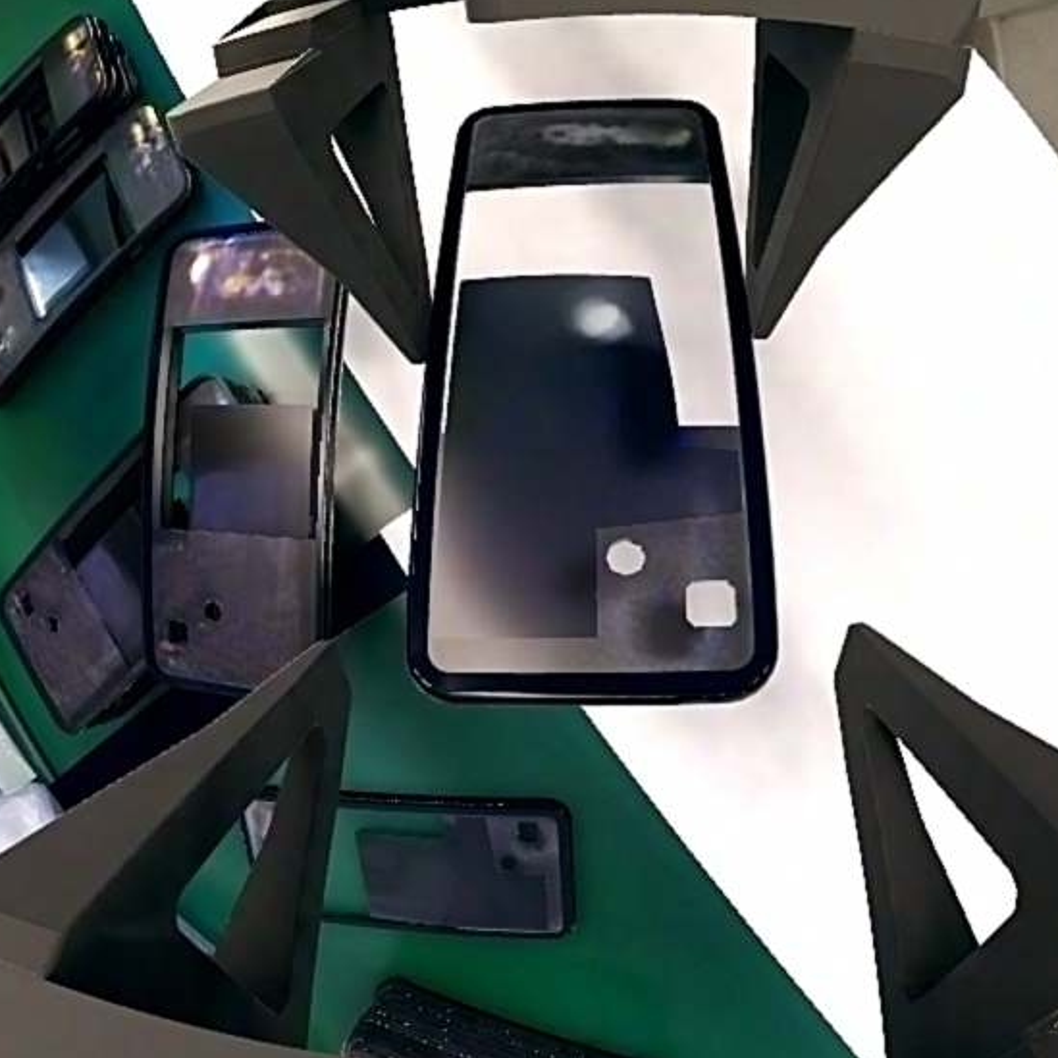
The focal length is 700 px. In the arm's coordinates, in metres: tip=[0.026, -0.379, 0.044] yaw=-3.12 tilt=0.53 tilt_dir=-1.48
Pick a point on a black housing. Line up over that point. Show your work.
Black housing: at (590, 392)
Going straight down, the gripper lands at: (593, 647)
Offset right in the picture ≈ -0.001 m
Offset up in the picture ≈ 0.050 m
Picture right, in the arm's axes = (cos(yaw), sin(yaw)) = (cos(-3.12), sin(-3.12)) = (-1.000, -0.022)
Picture up, in the arm's axes = (-sin(yaw), cos(yaw)) = (0.022, -1.000)
Move = offset right × picture right + offset up × picture up = -0.001 × (-1.000, -0.022) + 0.050 × (0.022, -1.000) = (0.002, -0.050) m
Target = tip + move = (0.026, -0.379) + (0.002, -0.050) = (0.028, -0.429) m
Length of the move = √(0.002² + (-0.050)²) = 0.050 m
Lined up before moving (within 0.02 m)? 0.050 ≥ 0.02, so no
